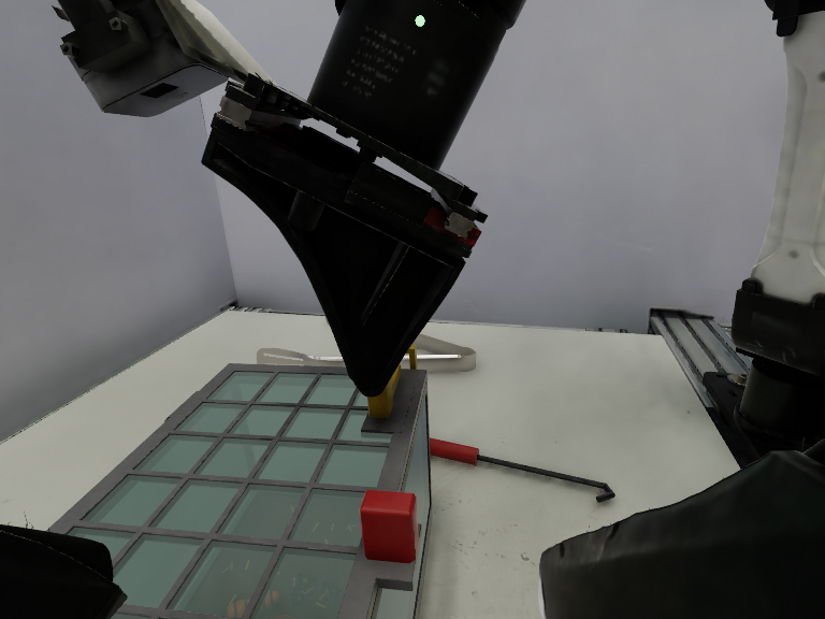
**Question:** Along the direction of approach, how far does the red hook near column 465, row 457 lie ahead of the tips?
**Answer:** About 292mm along the axis.

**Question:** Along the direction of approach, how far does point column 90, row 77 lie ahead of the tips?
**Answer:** About 87mm along the axis.

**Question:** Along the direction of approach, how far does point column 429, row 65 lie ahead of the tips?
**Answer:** About 76mm along the axis.

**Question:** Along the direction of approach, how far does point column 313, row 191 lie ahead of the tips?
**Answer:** About 81mm along the axis.

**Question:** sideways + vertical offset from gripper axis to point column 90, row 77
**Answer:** Shift 96mm to the left and 115mm up.

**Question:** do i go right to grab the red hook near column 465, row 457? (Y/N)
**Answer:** Y

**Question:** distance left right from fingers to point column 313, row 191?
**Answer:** Looks like 18mm to the left.

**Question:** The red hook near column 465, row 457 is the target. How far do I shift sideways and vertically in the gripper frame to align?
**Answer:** Go 64mm to the right and 135mm down.

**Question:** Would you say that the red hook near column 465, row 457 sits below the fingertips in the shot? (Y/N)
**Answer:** N.

